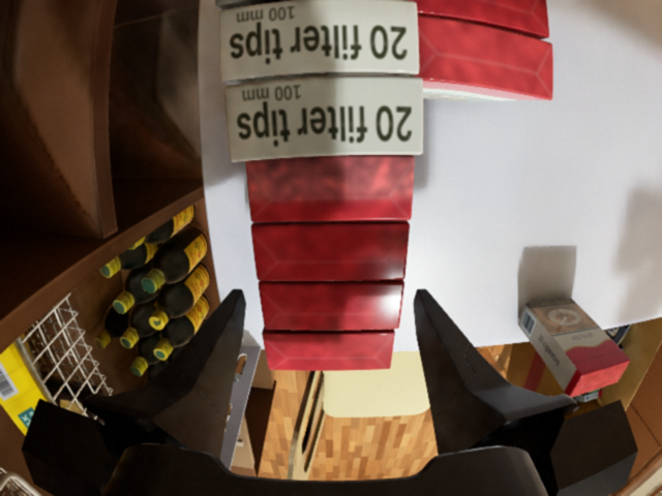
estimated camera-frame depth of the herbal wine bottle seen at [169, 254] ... 45.1cm.
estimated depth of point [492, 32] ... 7.9cm.
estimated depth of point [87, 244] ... 23.9cm.
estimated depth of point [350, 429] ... 165.1cm.
